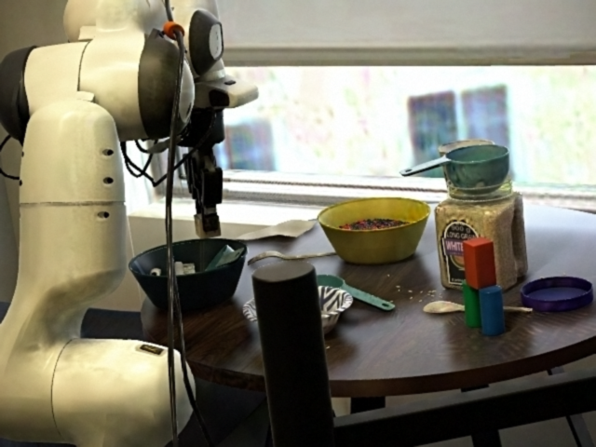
Input: Quick check: how far is the blue cylinder at pixel (x=494, y=328) from the yellow bowl at pixel (x=402, y=237) (cm)? Answer in a sentence.
Output: A straight line from the blue cylinder at pixel (x=494, y=328) to the yellow bowl at pixel (x=402, y=237) would be 35 centimetres long.
Input: How much distance lies between the light spoon at pixel (x=444, y=305) and the teal container at pixel (x=487, y=171), point to point (cm)? Answer in a sentence.
Output: The 3D distance between the light spoon at pixel (x=444, y=305) and the teal container at pixel (x=487, y=171) comes to 19 centimetres.
Input: Measure how far the spot at pixel (x=72, y=47) and the spot at pixel (x=470, y=210) are from each other. Report lengths in cm. Answer in a sentence.
Output: The vector from the spot at pixel (x=72, y=47) to the spot at pixel (x=470, y=210) has a length of 68 centimetres.
Input: For this image, determine the depth of the spot at pixel (x=330, y=372). Report lengths in cm. Answer in a sentence.
Output: The camera is separated from the spot at pixel (x=330, y=372) by 192 centimetres.
Input: Which is farther out, the blue cylinder at pixel (x=494, y=328) or the yellow bowl at pixel (x=402, y=237)? Answer in a sentence.
Output: Seen from the camera, of the blue cylinder at pixel (x=494, y=328) and the yellow bowl at pixel (x=402, y=237) the further one is the yellow bowl.
Input: the teal container at pixel (x=487, y=171) further than 300 centimetres from cam
Output: No.
Input: Which is the more faraway one, the light spoon at pixel (x=444, y=305) or the spot at pixel (x=72, y=47)? Answer in a sentence.
Output: For the light spoon at pixel (x=444, y=305) versus the spot at pixel (x=72, y=47), the deeper object is the light spoon at pixel (x=444, y=305).
Input: how far away is the spot at pixel (x=84, y=330) from the camera in this shot
Report lengths in cm. Answer in a sentence.
Output: In this image, the depth of the spot at pixel (x=84, y=330) is roughly 318 centimetres.
